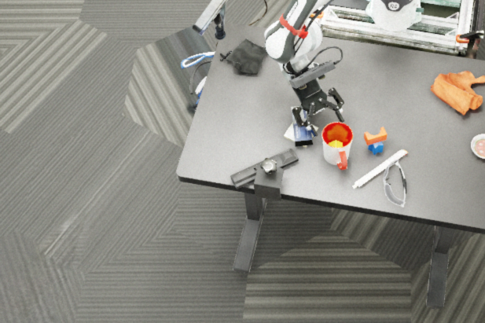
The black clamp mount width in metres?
The real width of the black clamp mount is roughly 0.08 metres.

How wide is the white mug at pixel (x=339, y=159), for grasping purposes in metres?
Measured across, the white mug at pixel (x=339, y=159) comes to 0.08 metres.

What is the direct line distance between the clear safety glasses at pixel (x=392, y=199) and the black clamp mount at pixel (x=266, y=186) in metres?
As the crow flies, the clear safety glasses at pixel (x=392, y=199) to the black clamp mount at pixel (x=266, y=186) is 0.36 metres.

